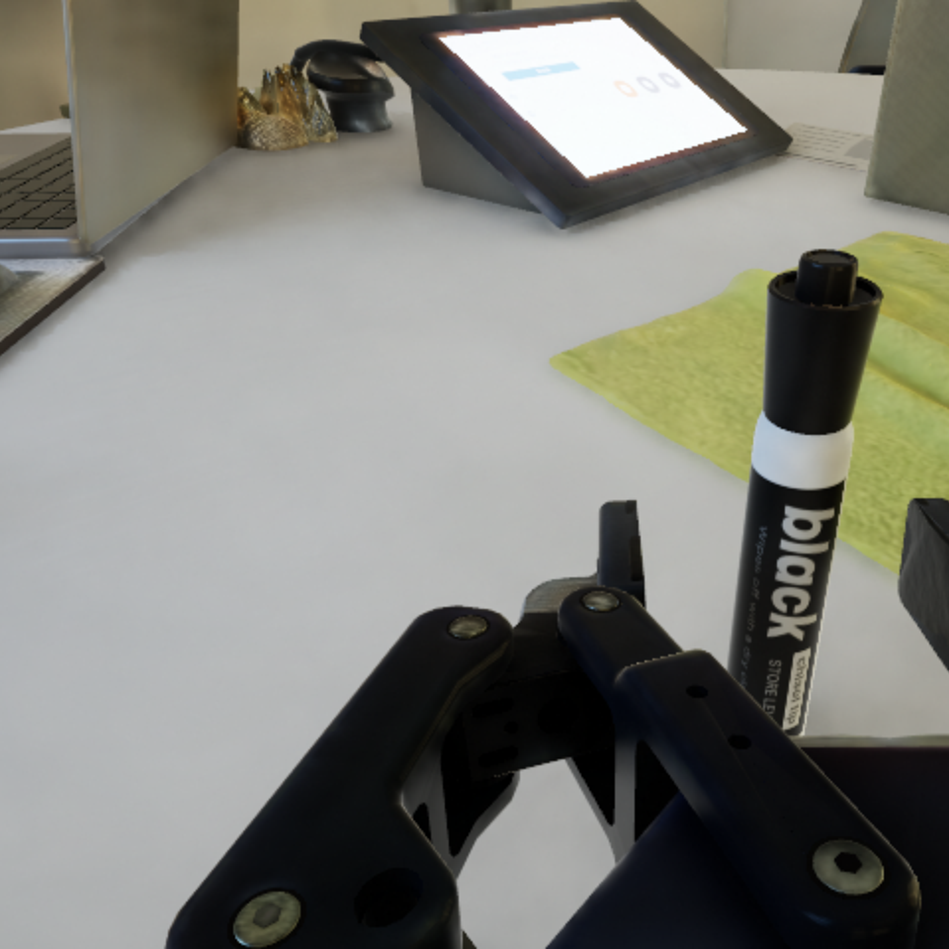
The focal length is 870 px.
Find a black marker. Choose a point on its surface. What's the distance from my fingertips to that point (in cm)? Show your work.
Where the fingertips would meet: pixel (766, 538), depth ≈ 17.1 cm
Black marker: pixel (803, 509), depth ≈ 15.3 cm
Ahead = object depth - fingertip depth = 15.3 - 17.1 = -1.8 cm
Right of the fingertips ≈ 0.3 cm
Down from the fingertips ≈ -0.6 cm
Straight-line distance = √(ahead² + right² + down²) = √((-1.8)² + 0.3² + (-0.6)²) = 1.9 cm
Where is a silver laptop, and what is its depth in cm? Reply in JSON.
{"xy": [10, 192], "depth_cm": 55.5}
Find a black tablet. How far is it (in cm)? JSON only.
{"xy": [528, 82], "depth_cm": 62.0}
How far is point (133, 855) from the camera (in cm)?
18.1
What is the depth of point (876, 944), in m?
0.067
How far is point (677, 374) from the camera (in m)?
0.370
